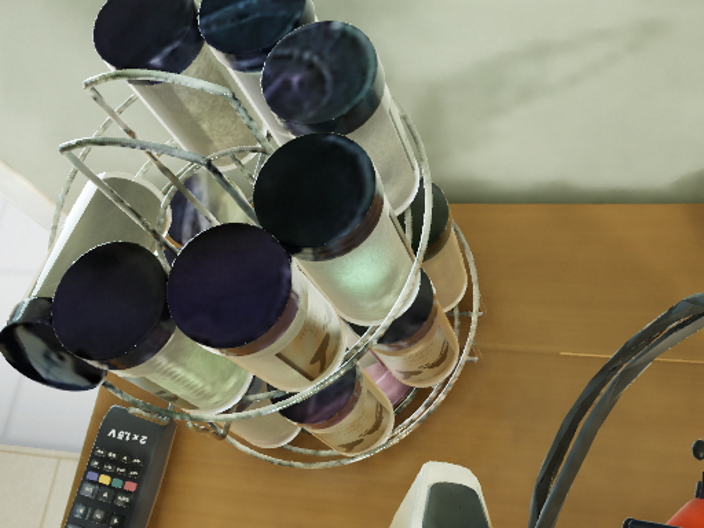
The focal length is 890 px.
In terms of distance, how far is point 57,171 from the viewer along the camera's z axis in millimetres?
664

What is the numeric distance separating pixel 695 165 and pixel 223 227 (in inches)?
12.76

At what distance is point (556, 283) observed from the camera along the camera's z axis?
0.52 metres

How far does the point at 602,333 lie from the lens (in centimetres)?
50.2

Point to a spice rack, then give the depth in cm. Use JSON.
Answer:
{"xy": [399, 392], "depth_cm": 51.4}

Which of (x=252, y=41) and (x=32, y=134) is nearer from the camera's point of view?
(x=252, y=41)

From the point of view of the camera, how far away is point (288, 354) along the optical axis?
1.053ft

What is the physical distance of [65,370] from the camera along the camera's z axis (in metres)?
0.36

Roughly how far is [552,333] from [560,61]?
0.16 metres

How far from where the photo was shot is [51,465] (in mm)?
1563

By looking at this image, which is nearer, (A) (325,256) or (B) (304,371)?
(A) (325,256)

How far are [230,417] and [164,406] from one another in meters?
0.22

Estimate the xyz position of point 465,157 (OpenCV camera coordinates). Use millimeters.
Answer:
(70, -66, 549)

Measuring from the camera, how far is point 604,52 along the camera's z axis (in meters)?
0.43

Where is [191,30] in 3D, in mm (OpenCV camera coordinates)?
(-63, -91, 348)

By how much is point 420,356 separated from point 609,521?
133mm

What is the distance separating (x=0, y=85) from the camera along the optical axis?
1.834 ft

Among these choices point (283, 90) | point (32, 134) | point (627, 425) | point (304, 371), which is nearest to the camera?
point (283, 90)
